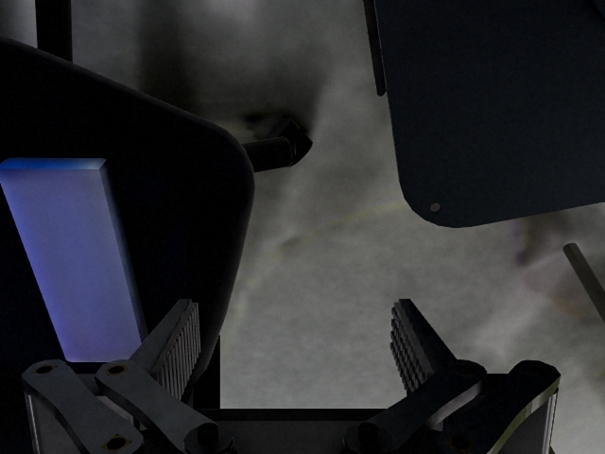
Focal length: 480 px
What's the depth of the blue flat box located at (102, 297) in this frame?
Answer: About 0.302 m.
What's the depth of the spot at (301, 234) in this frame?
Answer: About 0.862 m.
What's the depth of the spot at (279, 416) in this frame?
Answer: About 0.122 m.
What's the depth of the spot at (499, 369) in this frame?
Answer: About 1.056 m.
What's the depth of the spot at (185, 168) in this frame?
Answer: About 0.281 m.
